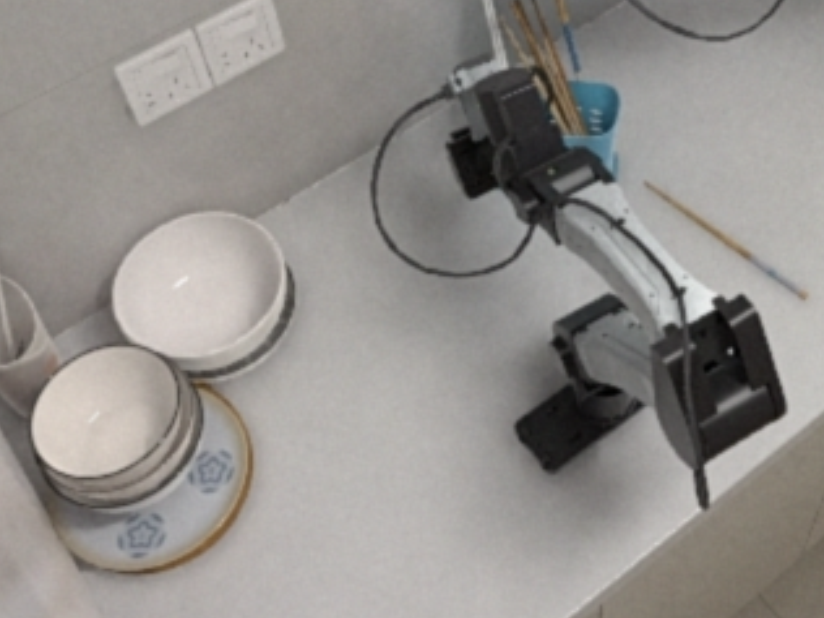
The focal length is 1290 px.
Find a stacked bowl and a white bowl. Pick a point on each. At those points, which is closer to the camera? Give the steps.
Stacked bowl: at (84, 439), depth ≈ 129.0 cm
White bowl: at (225, 280), depth ≈ 146.8 cm
Comparison: 129.0 < 146.8
Answer: stacked bowl
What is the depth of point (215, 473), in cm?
133.2
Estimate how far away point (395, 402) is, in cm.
139.7
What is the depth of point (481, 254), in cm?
151.4
